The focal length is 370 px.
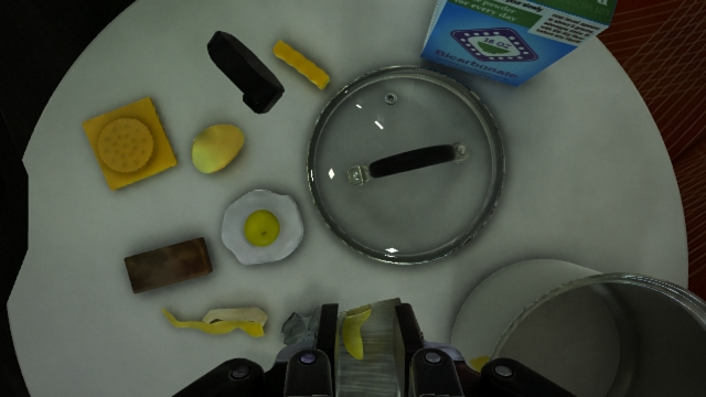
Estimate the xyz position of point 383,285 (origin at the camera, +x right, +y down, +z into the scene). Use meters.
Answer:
(0.027, 0.077, 0.331)

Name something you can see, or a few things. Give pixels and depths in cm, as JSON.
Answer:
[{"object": "toy food", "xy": [218, 140], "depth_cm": 31.9}, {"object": "toy fried egg", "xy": [271, 236], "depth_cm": 31.9}, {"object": "round toy cracker", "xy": [121, 141], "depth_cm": 32.1}, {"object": "yellow toy fry", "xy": [305, 64], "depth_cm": 31.7}, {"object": "toy chocolate bar", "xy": [179, 258], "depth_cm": 32.0}, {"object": "glass pot lid", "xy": [394, 200], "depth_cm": 30.3}]

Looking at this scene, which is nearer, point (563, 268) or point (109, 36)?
point (563, 268)

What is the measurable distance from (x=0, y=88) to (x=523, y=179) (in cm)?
137.7

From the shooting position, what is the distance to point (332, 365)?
0.117 meters

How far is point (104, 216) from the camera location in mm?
329

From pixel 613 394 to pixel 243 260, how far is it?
343mm

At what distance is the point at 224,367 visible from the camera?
10.4 centimetres

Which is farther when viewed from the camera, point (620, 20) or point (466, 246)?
point (620, 20)

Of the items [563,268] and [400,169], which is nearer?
[400,169]

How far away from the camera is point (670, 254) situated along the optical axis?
13.08 inches

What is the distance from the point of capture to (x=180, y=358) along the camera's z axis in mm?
331

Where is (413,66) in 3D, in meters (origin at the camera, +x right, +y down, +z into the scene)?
(0.051, -0.111, 0.315)

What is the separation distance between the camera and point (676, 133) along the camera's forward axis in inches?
24.36

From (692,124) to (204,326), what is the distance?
0.783 metres

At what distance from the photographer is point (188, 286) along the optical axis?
330 millimetres

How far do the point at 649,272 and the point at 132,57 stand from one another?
49.4 centimetres

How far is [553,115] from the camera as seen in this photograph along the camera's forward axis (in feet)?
1.084
